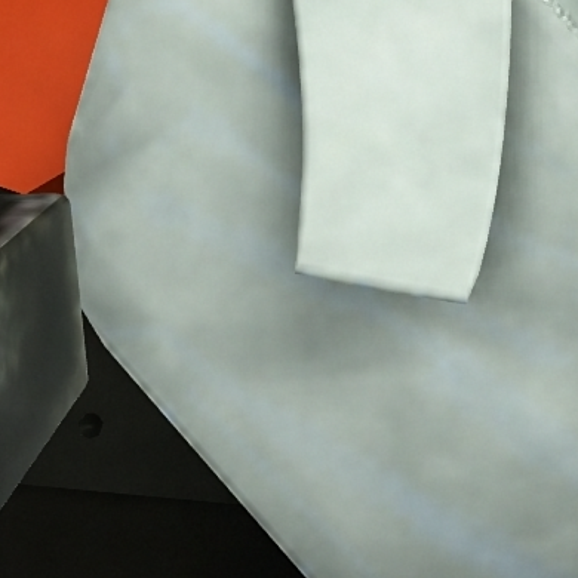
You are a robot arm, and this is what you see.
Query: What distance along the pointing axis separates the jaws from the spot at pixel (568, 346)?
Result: Estimated 0.009 m.
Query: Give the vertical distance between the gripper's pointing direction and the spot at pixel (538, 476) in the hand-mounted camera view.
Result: Around 0.036 m down, I think.
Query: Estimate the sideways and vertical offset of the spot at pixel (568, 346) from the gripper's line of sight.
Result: Slide 0.010 m right and 0.017 m down.
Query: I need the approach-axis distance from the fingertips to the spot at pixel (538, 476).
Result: Looks like 0.009 m.
